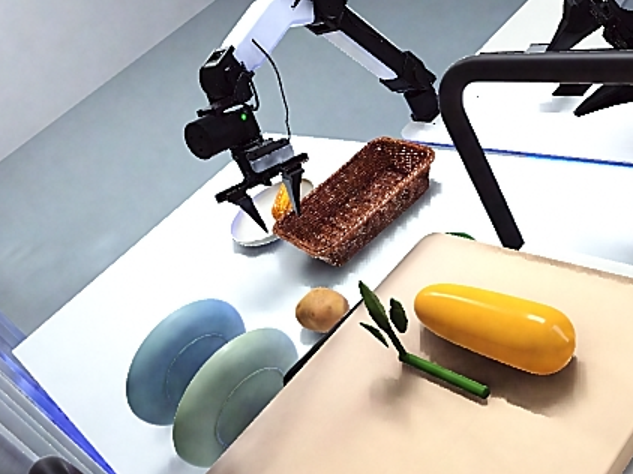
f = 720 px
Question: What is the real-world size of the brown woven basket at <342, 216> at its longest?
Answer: 28.5 centimeters

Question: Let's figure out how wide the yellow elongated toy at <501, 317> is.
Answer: 3.8 centimeters

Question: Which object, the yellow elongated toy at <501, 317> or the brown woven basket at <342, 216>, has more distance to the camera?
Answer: the brown woven basket

